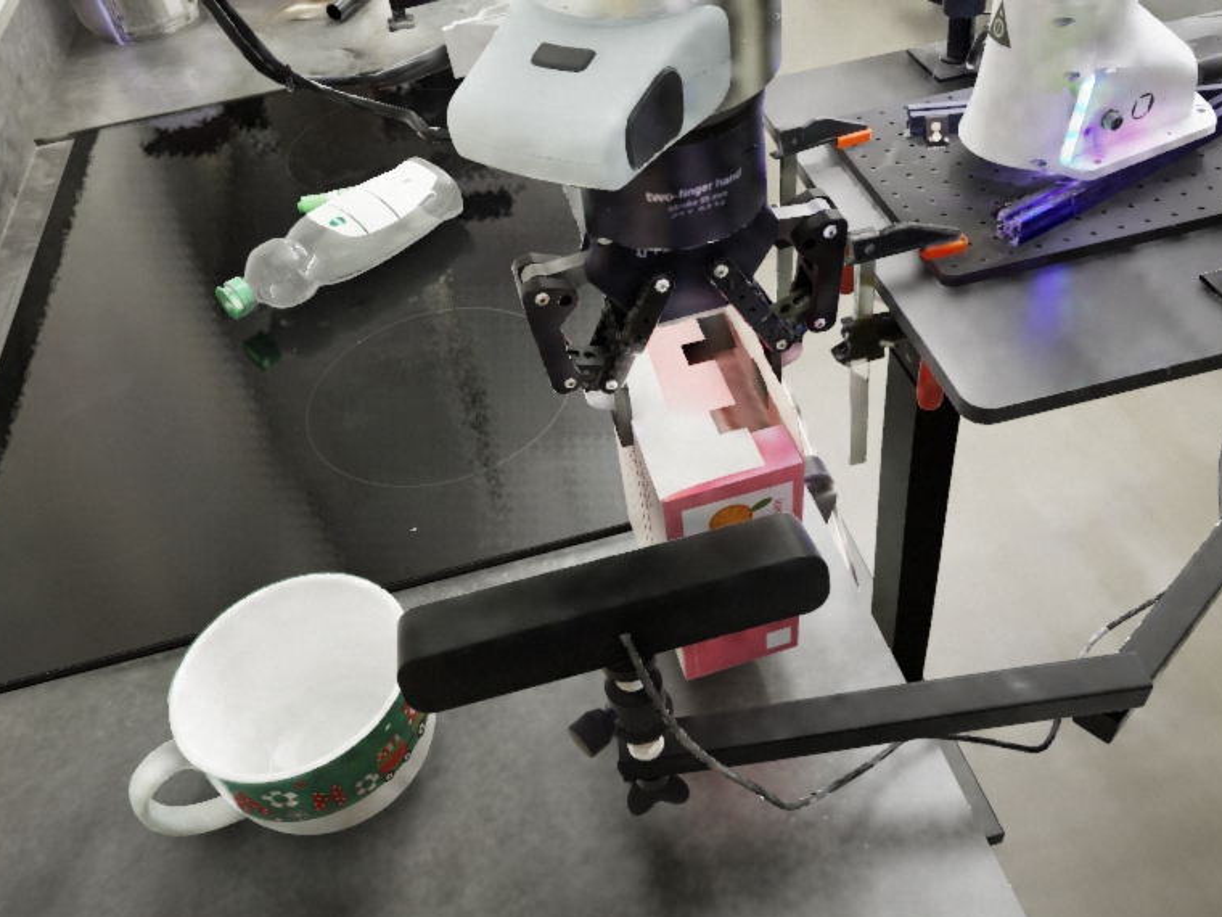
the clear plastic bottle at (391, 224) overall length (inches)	8.0
